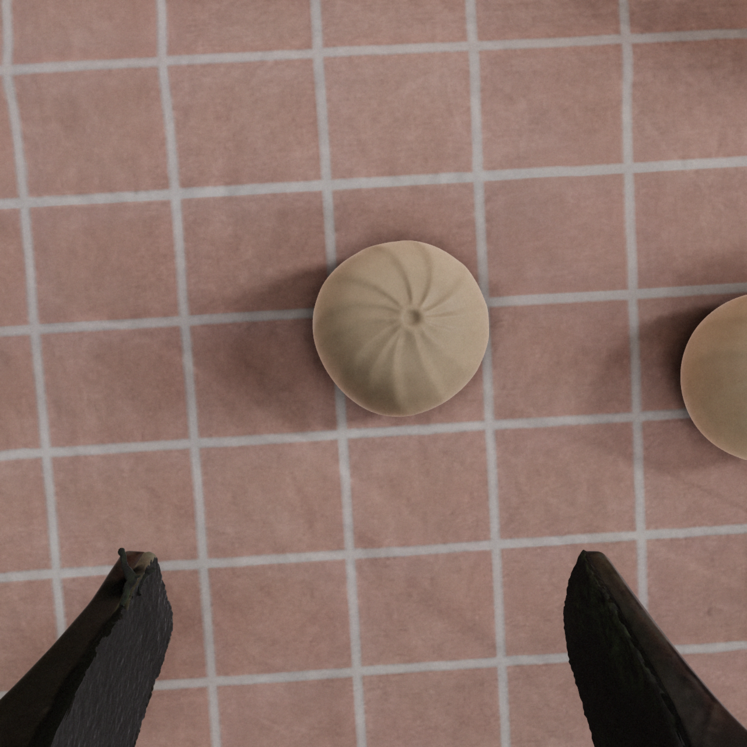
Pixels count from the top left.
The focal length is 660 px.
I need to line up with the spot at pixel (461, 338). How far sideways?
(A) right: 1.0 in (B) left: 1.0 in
A

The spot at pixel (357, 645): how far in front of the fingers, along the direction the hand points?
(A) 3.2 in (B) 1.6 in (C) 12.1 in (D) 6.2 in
B

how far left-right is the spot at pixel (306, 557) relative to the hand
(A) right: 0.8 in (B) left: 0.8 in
B

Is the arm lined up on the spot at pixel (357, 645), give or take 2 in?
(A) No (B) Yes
A

